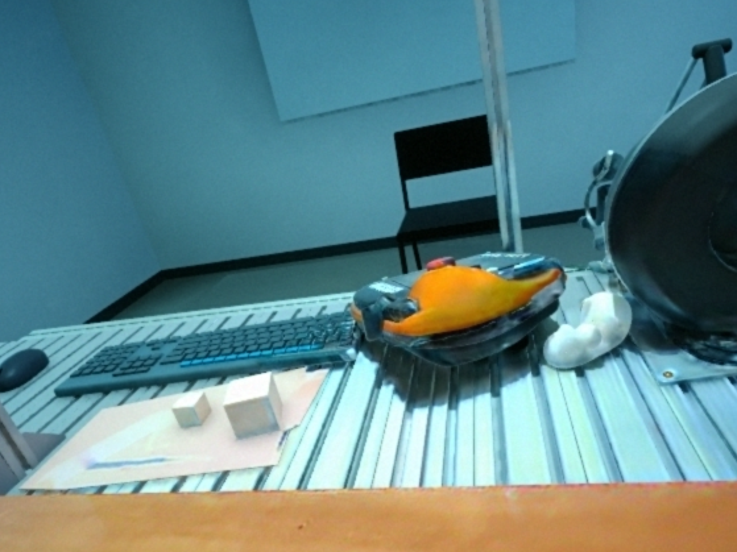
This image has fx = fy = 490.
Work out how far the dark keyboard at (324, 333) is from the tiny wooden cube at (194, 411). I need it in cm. approximately 20.2 cm
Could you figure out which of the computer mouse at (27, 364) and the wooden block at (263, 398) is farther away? the computer mouse
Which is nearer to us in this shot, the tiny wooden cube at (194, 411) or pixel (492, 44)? the tiny wooden cube at (194, 411)
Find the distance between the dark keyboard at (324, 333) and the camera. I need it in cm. approximately 68.7 cm
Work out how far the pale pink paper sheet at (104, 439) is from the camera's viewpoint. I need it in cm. approximately 58.7 cm
